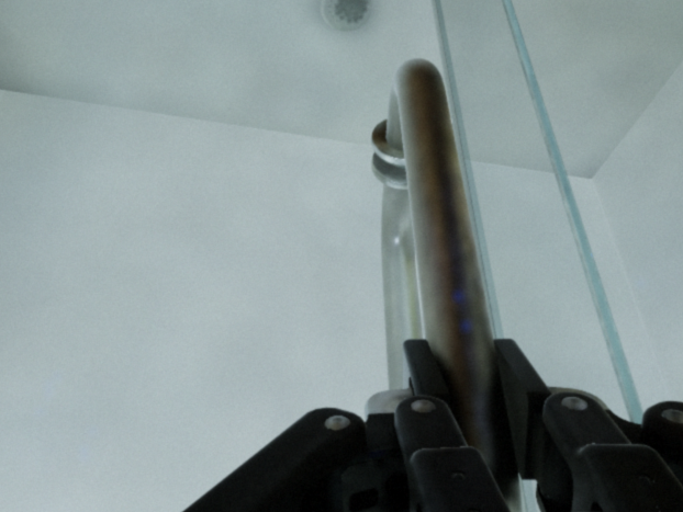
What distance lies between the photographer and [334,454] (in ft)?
0.361

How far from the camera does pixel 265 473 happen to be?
10.3cm

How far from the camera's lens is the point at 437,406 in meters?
0.123

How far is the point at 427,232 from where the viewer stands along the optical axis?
0.589ft

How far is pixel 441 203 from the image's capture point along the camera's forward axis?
7.23 inches

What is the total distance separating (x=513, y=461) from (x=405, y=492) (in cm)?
3.3

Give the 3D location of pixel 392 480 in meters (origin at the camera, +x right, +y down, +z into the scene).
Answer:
(0.010, 0.046, 0.119)

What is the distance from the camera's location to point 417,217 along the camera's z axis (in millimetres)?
187

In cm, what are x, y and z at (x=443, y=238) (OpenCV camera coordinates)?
(3.0, -0.5, 17.6)

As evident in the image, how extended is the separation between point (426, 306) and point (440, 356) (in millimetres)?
18

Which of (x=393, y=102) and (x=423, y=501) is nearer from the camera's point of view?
(x=423, y=501)

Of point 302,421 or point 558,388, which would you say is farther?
point 558,388

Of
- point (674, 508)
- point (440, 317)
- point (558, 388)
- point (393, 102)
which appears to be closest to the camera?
point (674, 508)

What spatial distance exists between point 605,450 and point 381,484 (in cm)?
4.3

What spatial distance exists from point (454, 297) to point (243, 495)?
8.6cm

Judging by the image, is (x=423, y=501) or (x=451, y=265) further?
(x=451, y=265)

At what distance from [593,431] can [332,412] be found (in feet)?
0.167

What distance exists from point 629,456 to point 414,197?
11.1 centimetres

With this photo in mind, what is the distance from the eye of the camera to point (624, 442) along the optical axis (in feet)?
0.352

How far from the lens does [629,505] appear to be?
8.6 cm

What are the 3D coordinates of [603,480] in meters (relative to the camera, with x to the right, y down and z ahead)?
(0.041, 0.035, 0.092)

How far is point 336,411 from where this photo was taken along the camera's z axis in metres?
0.122

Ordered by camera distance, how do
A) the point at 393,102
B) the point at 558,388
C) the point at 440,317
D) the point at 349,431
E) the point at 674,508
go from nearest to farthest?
the point at 674,508 → the point at 349,431 → the point at 558,388 → the point at 440,317 → the point at 393,102
